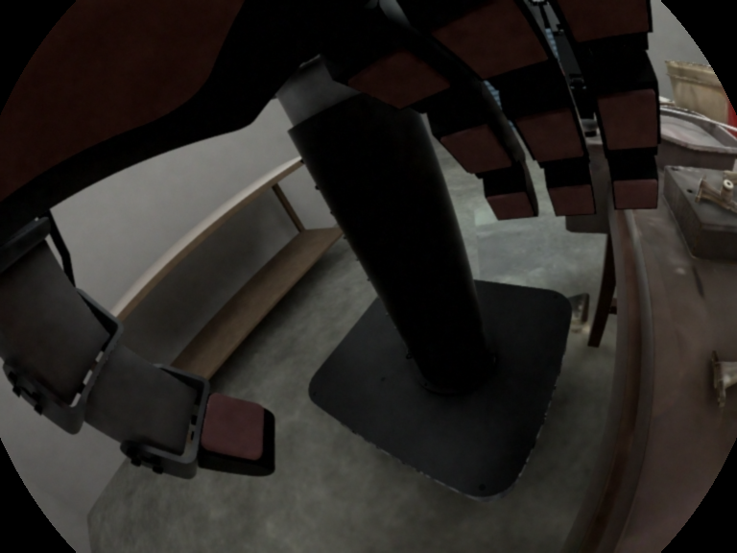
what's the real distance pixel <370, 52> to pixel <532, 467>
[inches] Roughly 38.3 inches
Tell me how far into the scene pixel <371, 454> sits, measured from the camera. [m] Roughly 0.868 metres
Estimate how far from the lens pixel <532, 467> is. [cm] Roughly 59.8 centimetres
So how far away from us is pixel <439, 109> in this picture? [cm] Roughly 10.3 centimetres
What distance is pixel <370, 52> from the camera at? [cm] Roughly 6.0 centimetres
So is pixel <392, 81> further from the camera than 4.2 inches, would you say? No
